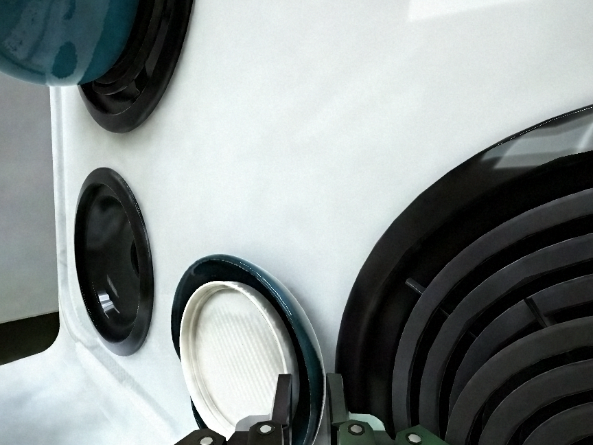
**Question:** Please report the distance between the lens and the point at (230, 198). Give it in inches. Reply in plain English.
**Answer:** The point at (230, 198) is at a depth of 9.2 inches.

**Question:** Distance of the point at (230, 198) relative to the point at (137, 415), in inches? Reply in plain English.
**Answer:** The distance from the point at (137, 415) to the point at (230, 198) is 9.9 inches.

**Question:** What's the depth of the point at (482, 57) in this frame, in inches? Reply in plain English.
**Answer:** The range from the camera to the point at (482, 57) is 5.2 inches.

**Question:** Let me know the depth of the point at (137, 415). Give it in inches. Reply in plain English.
**Answer:** From where the picture was taken, the point at (137, 415) is about 13.5 inches away.

**Question:** How far from the camera would you say the point at (262, 272) is, in inches? Reply in plain English.
**Answer:** The camera sees the point at (262, 272) at a depth of 7.2 inches.

